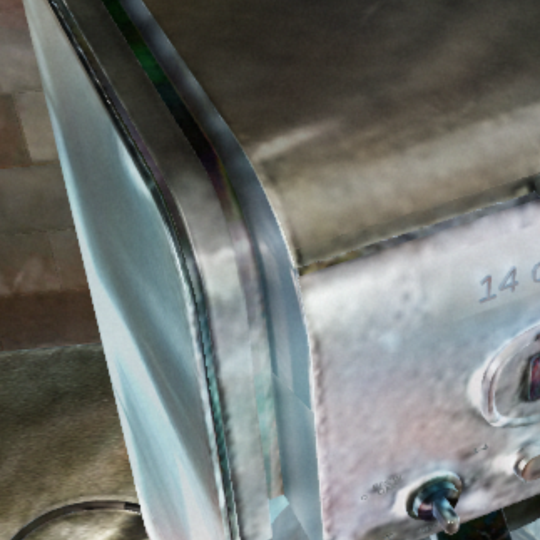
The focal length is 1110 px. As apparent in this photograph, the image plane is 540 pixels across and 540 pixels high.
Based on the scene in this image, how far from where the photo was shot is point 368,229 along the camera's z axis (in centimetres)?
26.3

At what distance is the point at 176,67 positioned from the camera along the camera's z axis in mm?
309

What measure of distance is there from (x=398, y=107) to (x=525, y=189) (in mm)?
37

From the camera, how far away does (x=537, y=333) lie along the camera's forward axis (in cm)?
29.2

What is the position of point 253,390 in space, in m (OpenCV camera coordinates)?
(-0.005, 0.034, 0.311)

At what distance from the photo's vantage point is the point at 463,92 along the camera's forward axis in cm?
28.2

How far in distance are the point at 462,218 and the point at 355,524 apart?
97 millimetres

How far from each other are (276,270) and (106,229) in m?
0.119

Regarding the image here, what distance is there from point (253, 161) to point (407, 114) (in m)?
0.041

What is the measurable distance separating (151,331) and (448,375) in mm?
107

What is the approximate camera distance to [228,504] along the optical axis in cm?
33.5

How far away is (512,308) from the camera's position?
28.5 centimetres

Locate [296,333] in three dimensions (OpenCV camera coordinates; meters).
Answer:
(0.007, 0.016, 0.276)

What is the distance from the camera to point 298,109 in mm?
278

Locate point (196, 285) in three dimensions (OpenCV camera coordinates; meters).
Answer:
(-0.019, 0.004, 0.283)

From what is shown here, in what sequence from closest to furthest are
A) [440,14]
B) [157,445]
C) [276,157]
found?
[276,157], [440,14], [157,445]

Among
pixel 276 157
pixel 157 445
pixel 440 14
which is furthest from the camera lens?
pixel 157 445

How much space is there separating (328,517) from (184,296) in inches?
2.95

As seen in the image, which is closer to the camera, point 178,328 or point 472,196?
point 472,196

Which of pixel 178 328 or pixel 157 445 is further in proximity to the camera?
pixel 157 445

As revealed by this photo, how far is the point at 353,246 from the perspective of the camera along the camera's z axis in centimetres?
26.2

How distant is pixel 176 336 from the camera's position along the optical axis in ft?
1.036
